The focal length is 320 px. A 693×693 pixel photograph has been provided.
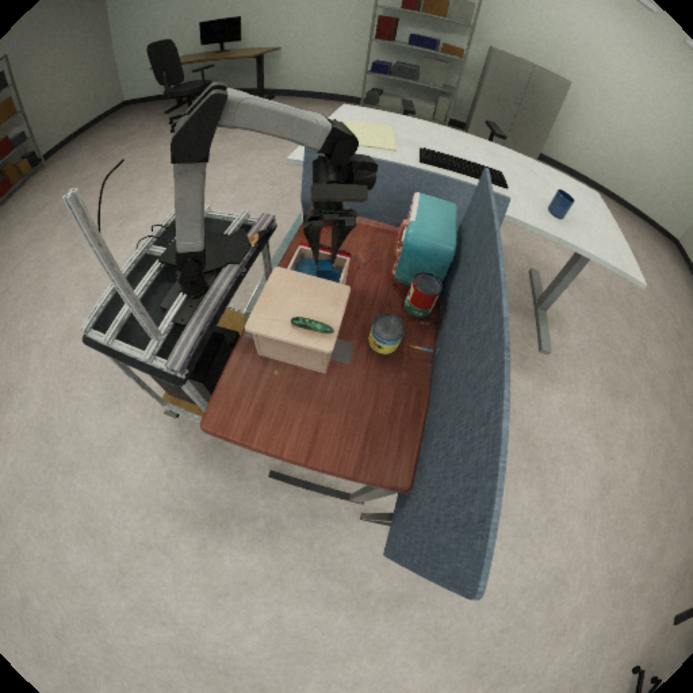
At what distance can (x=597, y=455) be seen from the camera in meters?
1.247

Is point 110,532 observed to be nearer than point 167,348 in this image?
No

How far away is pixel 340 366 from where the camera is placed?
625 millimetres

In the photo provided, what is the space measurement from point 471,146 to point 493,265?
46.11 inches

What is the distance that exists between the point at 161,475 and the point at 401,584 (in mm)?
1019

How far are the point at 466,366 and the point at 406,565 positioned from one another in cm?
31.8

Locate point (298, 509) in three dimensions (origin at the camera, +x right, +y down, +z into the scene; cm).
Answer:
(-17.8, 60.4, 106.8)

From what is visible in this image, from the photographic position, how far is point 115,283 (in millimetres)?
439

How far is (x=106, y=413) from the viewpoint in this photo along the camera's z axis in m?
1.142

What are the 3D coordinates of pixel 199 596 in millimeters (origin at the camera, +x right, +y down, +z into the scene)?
(-546, 929, 840)

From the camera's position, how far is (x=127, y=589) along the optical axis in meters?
0.787

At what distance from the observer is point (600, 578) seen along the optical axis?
35.83 inches

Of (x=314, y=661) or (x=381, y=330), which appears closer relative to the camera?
(x=381, y=330)

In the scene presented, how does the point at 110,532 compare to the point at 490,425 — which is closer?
the point at 490,425

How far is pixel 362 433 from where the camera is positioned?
22.06 inches

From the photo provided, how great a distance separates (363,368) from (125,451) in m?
1.145

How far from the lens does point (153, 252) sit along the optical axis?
0.762 metres

